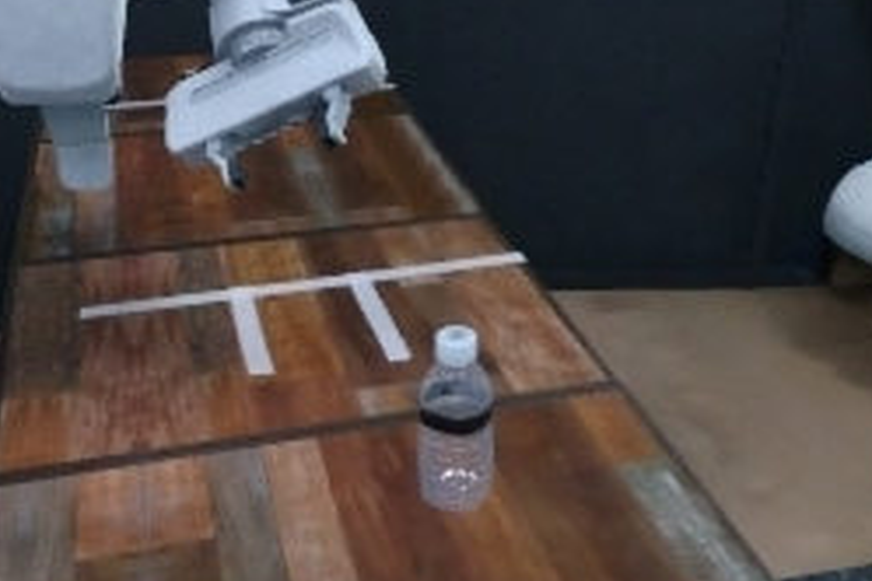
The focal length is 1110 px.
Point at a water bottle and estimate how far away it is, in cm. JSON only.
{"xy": [467, 393], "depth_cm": 88.1}
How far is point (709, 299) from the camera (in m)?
2.77
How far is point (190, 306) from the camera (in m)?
1.25
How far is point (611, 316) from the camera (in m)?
2.69
